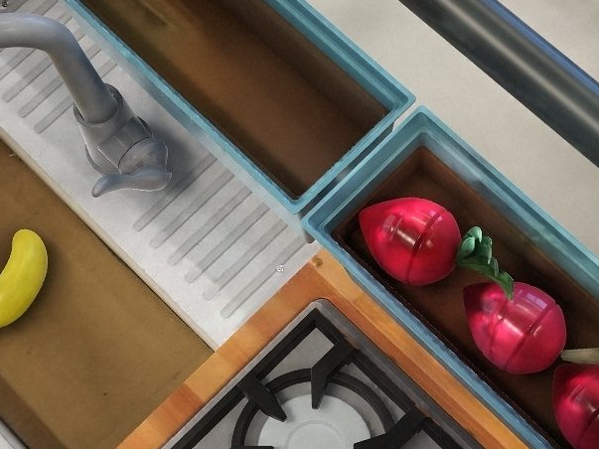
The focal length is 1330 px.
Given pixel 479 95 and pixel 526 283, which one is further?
pixel 479 95

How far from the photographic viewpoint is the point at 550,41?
1.595 m

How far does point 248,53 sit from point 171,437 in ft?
0.859

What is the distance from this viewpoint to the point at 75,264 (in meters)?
1.047

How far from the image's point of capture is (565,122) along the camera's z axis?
0.412 metres

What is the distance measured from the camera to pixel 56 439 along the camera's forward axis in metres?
0.984

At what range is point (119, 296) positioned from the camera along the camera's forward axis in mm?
1036

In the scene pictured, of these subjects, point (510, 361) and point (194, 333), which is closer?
point (510, 361)

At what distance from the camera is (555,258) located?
0.768 m

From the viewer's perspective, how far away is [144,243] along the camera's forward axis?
37.19 inches

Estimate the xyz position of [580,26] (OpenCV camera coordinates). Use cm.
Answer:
(33.7, -23.8, 159.8)

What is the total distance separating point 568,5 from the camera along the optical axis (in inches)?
63.33

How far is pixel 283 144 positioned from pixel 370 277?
0.417ft

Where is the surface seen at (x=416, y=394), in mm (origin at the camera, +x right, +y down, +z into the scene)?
(77, 112, 878)

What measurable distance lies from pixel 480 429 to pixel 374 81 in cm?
24.7

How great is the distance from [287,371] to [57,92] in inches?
10.97

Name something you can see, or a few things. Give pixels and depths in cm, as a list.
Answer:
- toy radish (410, 240): 75.5 cm
- yellow banana (19, 270): 100.6 cm
- grey tap lever (135, 176): 88.8 cm

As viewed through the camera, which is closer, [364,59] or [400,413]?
[364,59]
